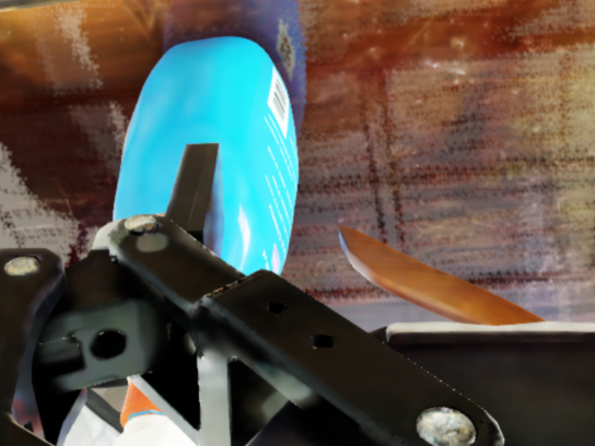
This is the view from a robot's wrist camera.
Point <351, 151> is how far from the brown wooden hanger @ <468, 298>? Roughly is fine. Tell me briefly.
Just about 15 centimetres.

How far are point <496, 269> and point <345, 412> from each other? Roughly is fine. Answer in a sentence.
It's about 50 centimetres.

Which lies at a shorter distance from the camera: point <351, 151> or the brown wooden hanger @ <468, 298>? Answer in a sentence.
The brown wooden hanger @ <468, 298> sits closer.

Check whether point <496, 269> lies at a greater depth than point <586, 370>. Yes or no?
Yes

